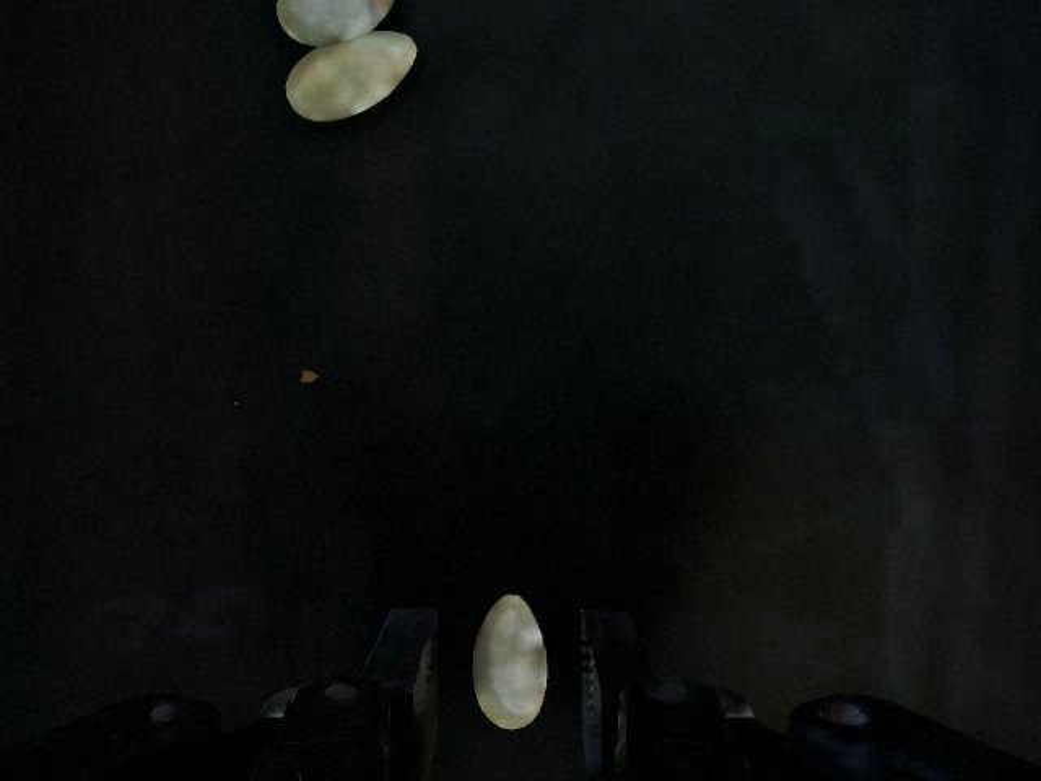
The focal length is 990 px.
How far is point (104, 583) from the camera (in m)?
0.165
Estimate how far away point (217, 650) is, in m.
0.166
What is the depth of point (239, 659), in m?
0.166
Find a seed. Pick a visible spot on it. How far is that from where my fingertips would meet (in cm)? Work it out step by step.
Where the fingertips would meet: at (509, 673), depth ≈ 15.9 cm
Seed: at (505, 637), depth ≈ 16.2 cm
Ahead = object depth - fingertip depth = 16.2 - 15.9 = 0.3 cm
Right of the fingertips ≈ -0.1 cm
Down from the fingertips ≈ -0.5 cm
Total distance = √(ahead² + right² + down²) = √(0.3² + (-0.1)² + (-0.5)²) = 0.6 cm
